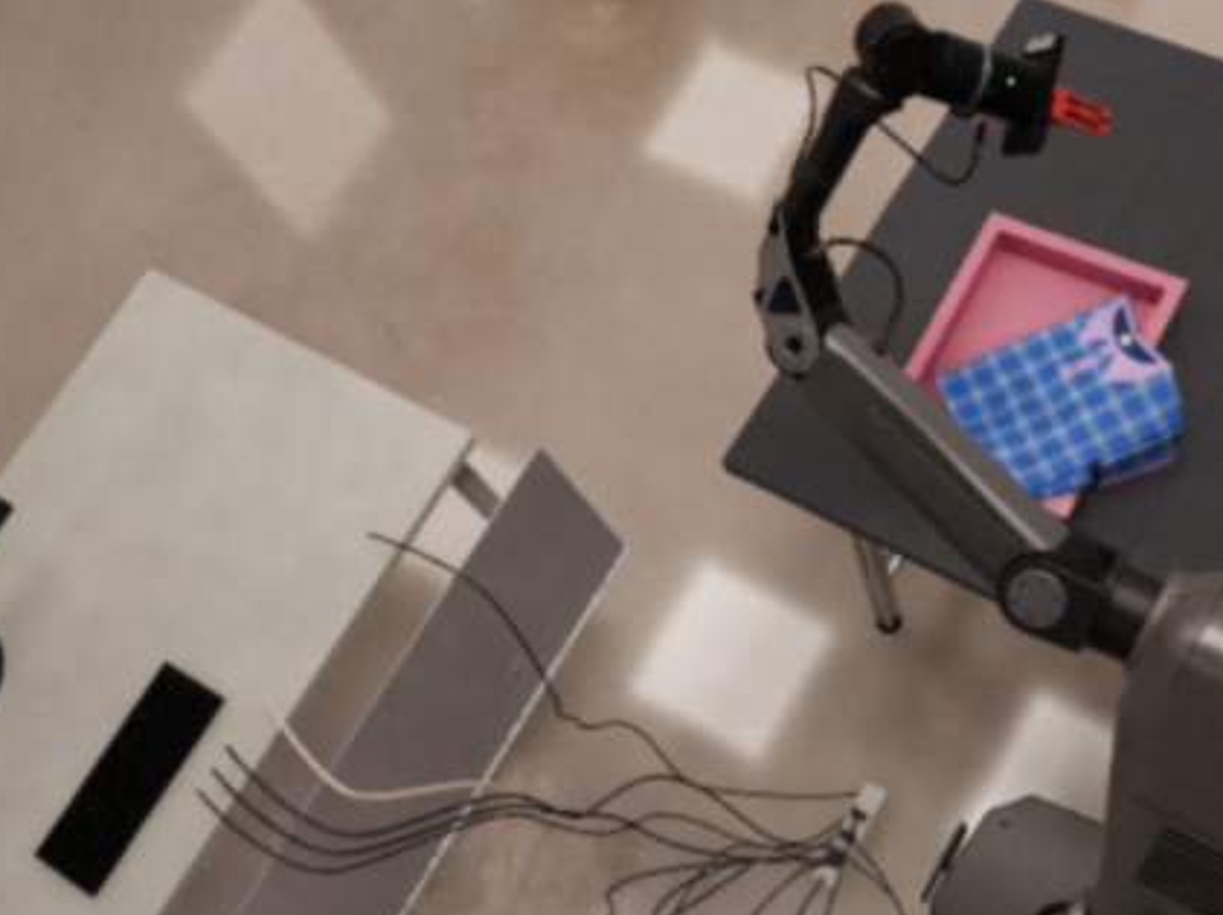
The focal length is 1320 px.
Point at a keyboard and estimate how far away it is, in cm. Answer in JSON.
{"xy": [91, 832], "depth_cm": 205.6}
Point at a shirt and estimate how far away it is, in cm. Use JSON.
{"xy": [1041, 408], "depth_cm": 180.4}
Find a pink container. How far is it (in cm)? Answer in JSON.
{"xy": [1029, 268], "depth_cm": 190.2}
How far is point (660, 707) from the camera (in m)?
2.809
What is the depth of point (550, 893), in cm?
274.0
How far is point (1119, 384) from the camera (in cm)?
176.5
